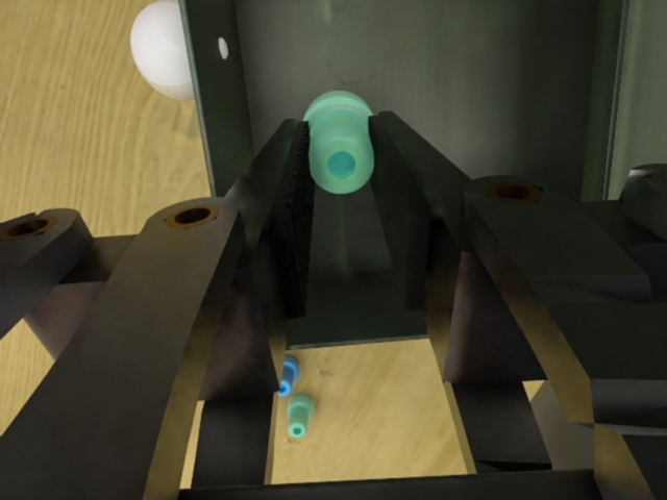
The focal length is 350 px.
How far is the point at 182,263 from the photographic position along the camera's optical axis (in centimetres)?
3.2

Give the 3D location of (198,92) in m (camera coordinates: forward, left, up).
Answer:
(0.092, 0.036, 0.042)

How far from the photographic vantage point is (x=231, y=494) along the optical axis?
0.064 feet

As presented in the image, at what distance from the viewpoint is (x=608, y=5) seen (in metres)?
0.081

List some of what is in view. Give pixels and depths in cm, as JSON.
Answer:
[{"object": "teal stepped cylinder", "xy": [346, 168], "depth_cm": 10.4}]

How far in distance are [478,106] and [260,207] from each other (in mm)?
129

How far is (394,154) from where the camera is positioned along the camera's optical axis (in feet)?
0.231

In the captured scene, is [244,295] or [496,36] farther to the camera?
[496,36]

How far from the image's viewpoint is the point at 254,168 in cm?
6.7

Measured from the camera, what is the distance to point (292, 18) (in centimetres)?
13.7

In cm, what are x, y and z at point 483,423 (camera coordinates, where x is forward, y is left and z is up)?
(4.5, -1.9, -2.2)

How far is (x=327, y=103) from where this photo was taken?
10.7cm

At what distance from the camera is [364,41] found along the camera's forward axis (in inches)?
5.48

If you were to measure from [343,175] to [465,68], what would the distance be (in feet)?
0.273

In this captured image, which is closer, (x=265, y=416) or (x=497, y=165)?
(x=265, y=416)

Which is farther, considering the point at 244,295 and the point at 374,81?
the point at 374,81

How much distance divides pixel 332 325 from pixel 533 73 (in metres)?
0.129

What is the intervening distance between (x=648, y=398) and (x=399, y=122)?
0.267 ft
